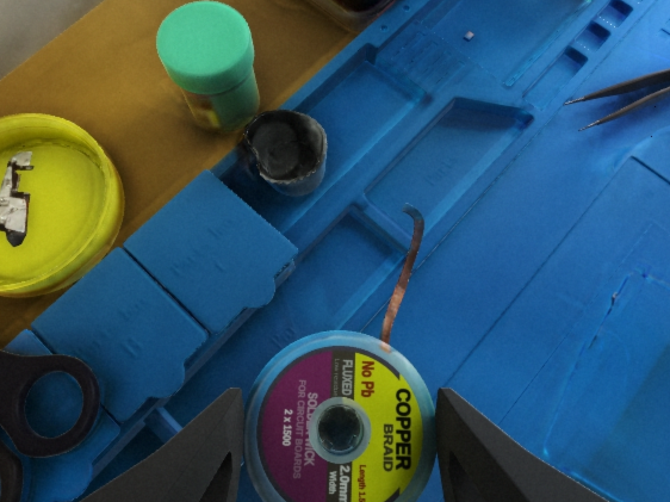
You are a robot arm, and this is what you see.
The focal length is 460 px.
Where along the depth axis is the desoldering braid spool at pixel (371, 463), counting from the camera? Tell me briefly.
It's about 11.0 centimeters away.
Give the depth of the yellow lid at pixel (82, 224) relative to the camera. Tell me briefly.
Its depth is about 18.6 centimeters.
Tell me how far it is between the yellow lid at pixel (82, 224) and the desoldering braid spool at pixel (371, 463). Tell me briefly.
About 14.8 centimeters.
